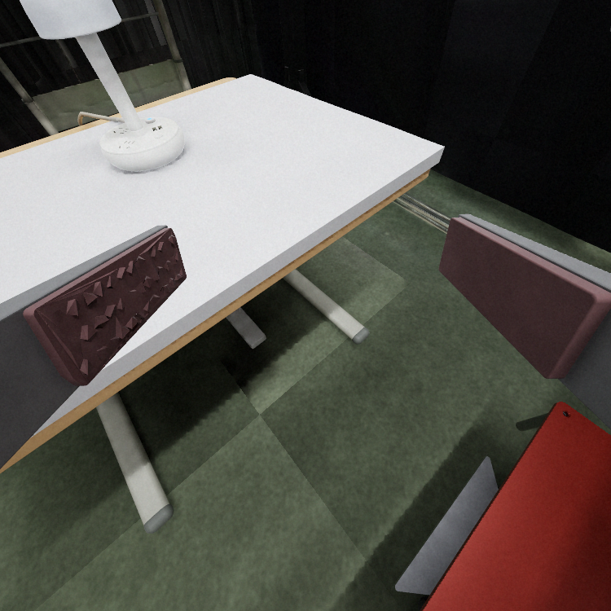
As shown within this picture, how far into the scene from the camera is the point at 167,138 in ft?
1.259

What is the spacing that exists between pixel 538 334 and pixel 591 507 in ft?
2.007

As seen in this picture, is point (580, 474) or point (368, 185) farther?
point (580, 474)

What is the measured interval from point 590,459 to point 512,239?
0.631 metres

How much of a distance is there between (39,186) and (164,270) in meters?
0.480

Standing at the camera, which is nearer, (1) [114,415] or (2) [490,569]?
(2) [490,569]

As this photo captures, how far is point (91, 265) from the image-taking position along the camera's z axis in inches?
2.46

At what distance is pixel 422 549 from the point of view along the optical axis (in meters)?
0.491

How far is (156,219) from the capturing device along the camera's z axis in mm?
328

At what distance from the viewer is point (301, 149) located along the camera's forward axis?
1.326 ft

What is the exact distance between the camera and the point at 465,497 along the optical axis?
0.530 m

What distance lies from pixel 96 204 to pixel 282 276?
0.897 feet

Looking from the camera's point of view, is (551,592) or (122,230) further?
(551,592)

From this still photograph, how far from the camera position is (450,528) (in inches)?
19.90

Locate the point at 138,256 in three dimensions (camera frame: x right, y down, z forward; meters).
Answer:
(-0.047, -0.014, 0.074)

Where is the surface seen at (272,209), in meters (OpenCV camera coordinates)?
(-0.041, -0.119, 0.326)

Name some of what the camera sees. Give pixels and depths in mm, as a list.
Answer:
- white table lamp (79, 20): 274 mm

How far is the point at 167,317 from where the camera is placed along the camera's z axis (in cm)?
24.6
